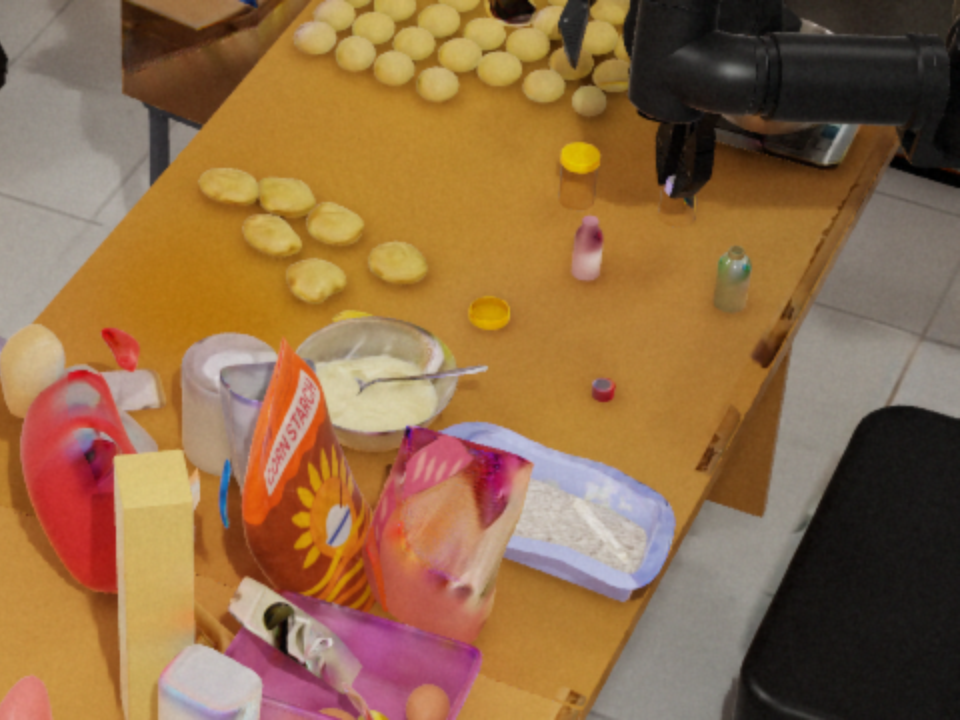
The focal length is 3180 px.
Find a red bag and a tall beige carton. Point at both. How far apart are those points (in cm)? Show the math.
Red bag: at (73, 499), depth ≈ 302.6 cm
Tall beige carton: at (157, 613), depth ≈ 286.4 cm
Difference in the image plane ≈ 13.0 cm
Depth difference = 302.6 - 286.4 = 16.2 cm
Distance = sqrt(difference in the image plane^2 + depth difference^2) = sqrt(13.0^2 + 16.2^2) = 20.8 cm
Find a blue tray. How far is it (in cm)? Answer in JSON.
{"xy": [661, 531], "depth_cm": 311.3}
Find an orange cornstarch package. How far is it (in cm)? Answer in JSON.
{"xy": [295, 457], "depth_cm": 302.2}
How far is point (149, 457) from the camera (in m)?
2.825
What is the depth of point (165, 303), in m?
3.469
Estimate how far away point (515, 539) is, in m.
3.123
